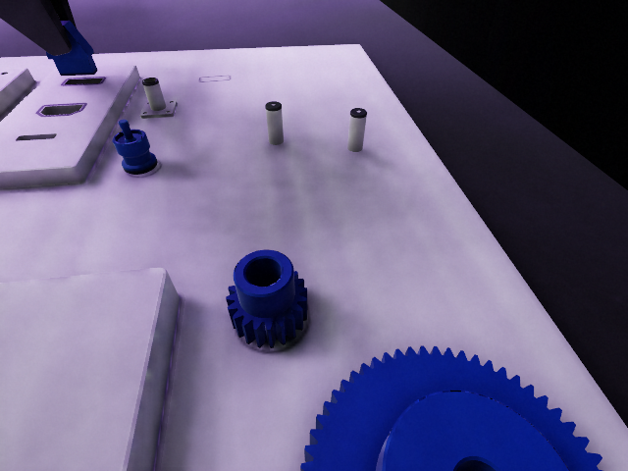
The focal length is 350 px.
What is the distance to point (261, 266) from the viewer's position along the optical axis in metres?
0.096

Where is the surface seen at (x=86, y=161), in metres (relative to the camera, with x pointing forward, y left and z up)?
(0.153, 0.100, 0.033)

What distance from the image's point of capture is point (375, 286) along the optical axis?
0.113 metres

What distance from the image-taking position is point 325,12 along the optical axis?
37.4 cm

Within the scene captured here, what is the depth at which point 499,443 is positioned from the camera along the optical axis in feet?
0.207

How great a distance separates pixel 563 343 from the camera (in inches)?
3.89

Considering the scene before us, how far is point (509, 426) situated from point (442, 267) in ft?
0.194

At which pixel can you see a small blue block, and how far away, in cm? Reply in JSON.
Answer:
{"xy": [83, 56], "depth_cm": 19.2}

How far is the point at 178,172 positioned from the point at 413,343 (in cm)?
12.1

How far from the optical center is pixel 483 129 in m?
0.198

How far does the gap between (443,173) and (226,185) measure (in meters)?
0.096

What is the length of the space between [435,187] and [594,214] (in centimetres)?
6.8

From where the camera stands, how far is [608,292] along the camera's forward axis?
11.9cm

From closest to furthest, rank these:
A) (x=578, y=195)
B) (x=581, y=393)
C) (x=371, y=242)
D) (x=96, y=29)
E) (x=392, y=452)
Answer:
1. (x=392, y=452)
2. (x=581, y=393)
3. (x=371, y=242)
4. (x=578, y=195)
5. (x=96, y=29)

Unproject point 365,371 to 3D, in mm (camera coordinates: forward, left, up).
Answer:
(83, -12, -32)

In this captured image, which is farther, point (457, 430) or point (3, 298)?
point (3, 298)

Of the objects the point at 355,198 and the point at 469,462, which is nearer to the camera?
the point at 469,462

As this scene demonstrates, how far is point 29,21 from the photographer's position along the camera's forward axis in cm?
17.0
